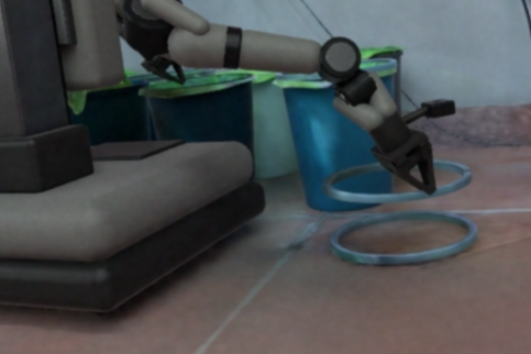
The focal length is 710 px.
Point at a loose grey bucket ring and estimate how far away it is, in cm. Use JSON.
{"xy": [355, 255], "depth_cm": 116.2}
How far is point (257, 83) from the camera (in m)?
1.780
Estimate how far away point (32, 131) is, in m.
1.107
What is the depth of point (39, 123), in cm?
112.0
